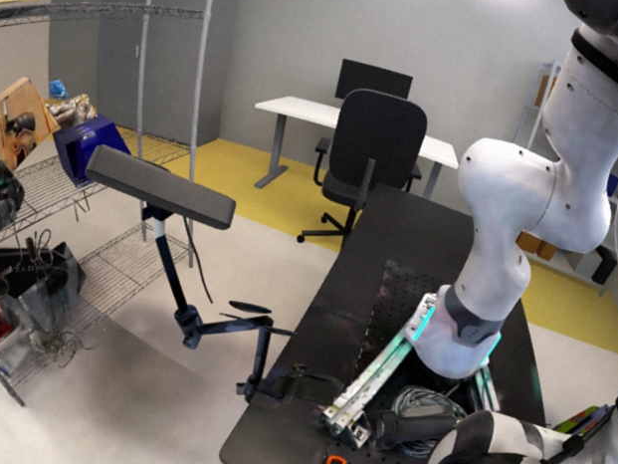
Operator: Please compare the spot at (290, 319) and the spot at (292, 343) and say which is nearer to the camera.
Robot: The spot at (292, 343).
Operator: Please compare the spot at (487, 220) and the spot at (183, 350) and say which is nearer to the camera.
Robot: The spot at (487, 220).
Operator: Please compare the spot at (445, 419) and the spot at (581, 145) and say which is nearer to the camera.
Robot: The spot at (581, 145).
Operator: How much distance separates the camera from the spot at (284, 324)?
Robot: 160.8 cm.
